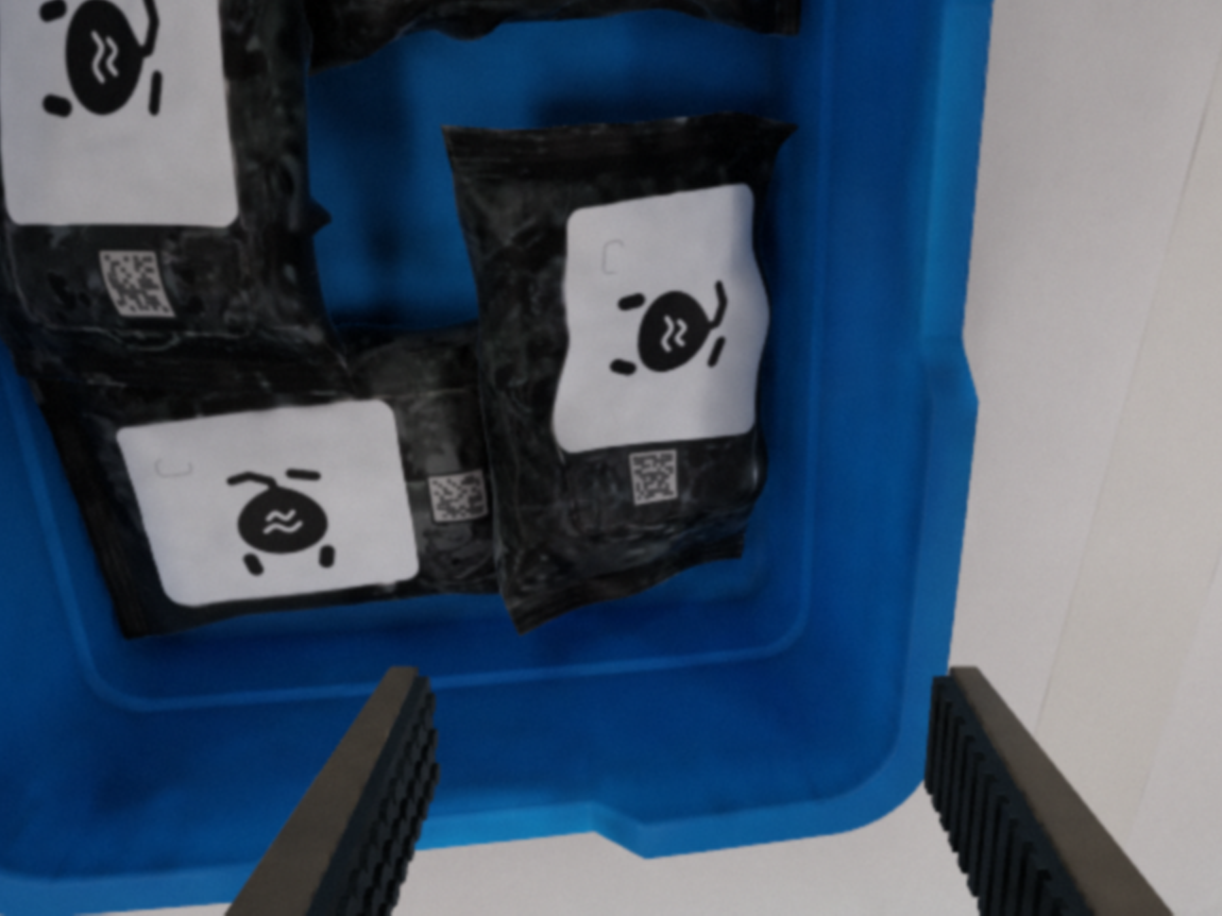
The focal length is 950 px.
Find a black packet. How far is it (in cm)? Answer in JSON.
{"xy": [583, 479], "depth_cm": 24.0}
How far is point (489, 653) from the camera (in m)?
0.28
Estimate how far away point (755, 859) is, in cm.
34.0
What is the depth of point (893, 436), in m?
0.22
